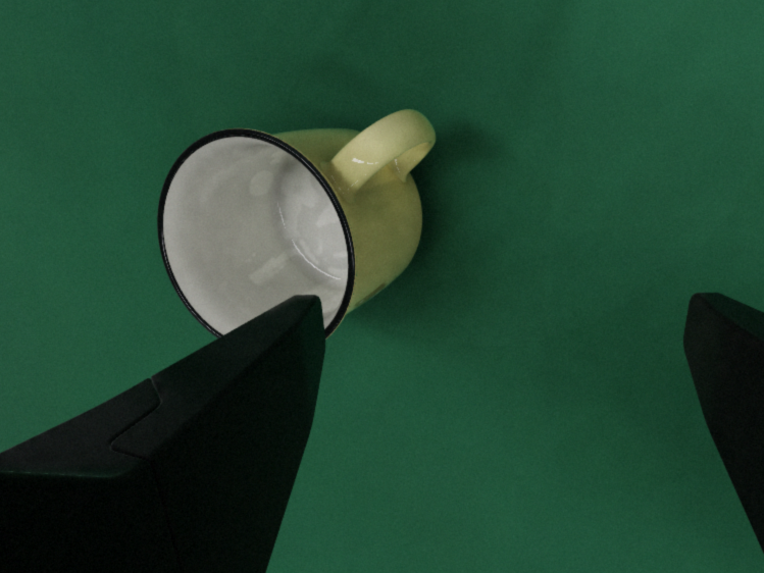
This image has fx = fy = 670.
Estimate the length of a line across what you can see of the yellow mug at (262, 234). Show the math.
Real span: about 11.8 cm
Opposite edges: (159, 246), (422, 218)
Span in the image = sqrt((422 - 159)^2 + (246 - 218)^2) = 264 px
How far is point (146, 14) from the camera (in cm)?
36.1
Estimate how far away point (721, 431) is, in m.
0.10
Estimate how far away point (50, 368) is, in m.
0.47
